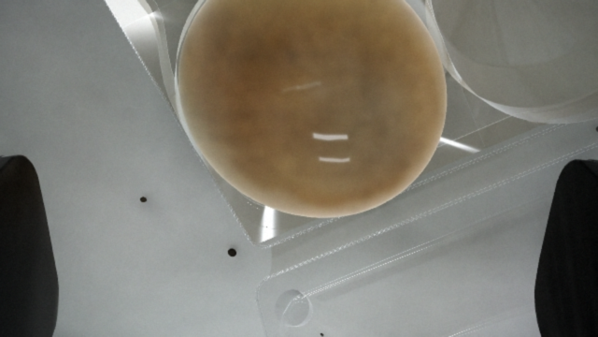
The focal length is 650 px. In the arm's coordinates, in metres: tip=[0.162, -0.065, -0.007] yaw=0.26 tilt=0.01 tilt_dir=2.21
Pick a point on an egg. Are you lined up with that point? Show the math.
Egg: pixel (244, 81)
Going straight down, the gripper lands at: (297, 144)
Offset right in the picture: about -0.007 m
Offset up in the picture: about 0.007 m
Picture right, in the arm's axes = (cos(yaw), sin(yaw)) = (cos(0.26), sin(0.26)) = (0.966, 0.257)
Picture up, in the arm's axes = (-sin(yaw), cos(yaw)) = (-0.257, 0.966)
Move = offset right * picture right + offset up * picture up = -0.007 * (0.966, 0.257) + 0.007 * (-0.257, 0.966) = (-0.009, 0.005) m
Goal = tip + move = (0.162, -0.065) + (-0.009, 0.005) = (0.153, -0.060) m
Length of the move = sqrt((-0.009)^2 + 0.005^2) = 0.010 m
Lined up (within 0.02 m)? 0.010 < 0.02, so yes
